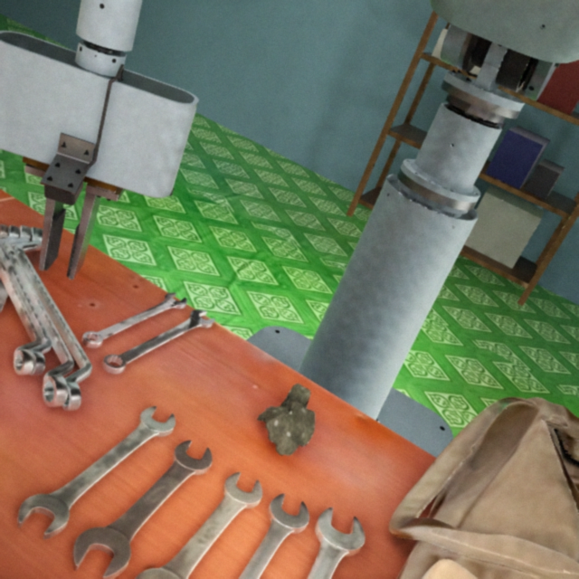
<question>Estimate how far from the lens the dark open end wrench at <181, 469> is.</question>
<answer>46.1 centimeters</answer>
<question>Taking 60 centimeters as the threshold, is the point at <490, 72> beyond it from the camera?</question>
<answer>Yes</answer>
<question>the depth at the long offset ring wrench at <52, 391>?</question>
<answer>48.0 centimeters</answer>
<question>Depth to the point at <217, 496>, please.</question>
<answer>45.9 centimeters</answer>
<question>What distance separates the combination wrench at <169, 299> from the camera?</question>
<answer>65.0 centimeters</answer>
<question>Given the point at <81, 219> and the large open end wrench at <336, 550>, return the one closer to the camera.</question>
<answer>The large open end wrench at <336, 550></answer>
<question>If I'm looking through this camera, how far away is the point at <62, 401>?</question>
<answer>46.8 centimeters</answer>
